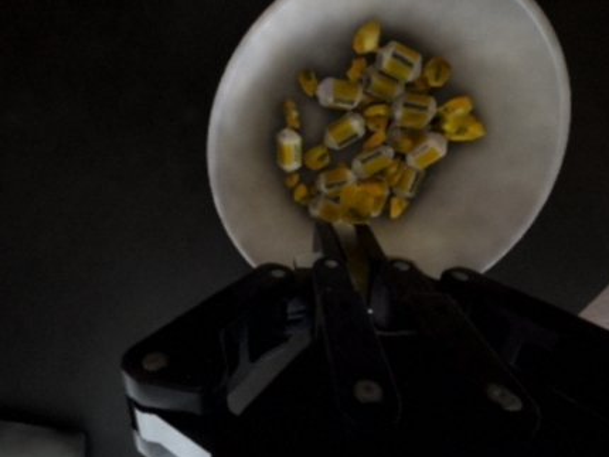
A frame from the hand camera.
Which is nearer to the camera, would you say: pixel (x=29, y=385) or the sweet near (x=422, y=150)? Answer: The sweet near (x=422, y=150)
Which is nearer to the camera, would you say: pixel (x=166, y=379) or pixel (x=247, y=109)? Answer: Pixel (x=166, y=379)
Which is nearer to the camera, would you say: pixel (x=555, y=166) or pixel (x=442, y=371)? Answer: Pixel (x=442, y=371)
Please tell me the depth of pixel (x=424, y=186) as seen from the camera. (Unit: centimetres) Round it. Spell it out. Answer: Twenty-four centimetres
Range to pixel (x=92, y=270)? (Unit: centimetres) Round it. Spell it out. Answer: Twenty-seven centimetres
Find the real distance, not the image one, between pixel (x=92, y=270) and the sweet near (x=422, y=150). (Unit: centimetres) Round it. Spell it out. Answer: Twenty-four centimetres
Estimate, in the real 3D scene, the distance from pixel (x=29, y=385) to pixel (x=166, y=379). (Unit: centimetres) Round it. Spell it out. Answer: Thirty-four centimetres
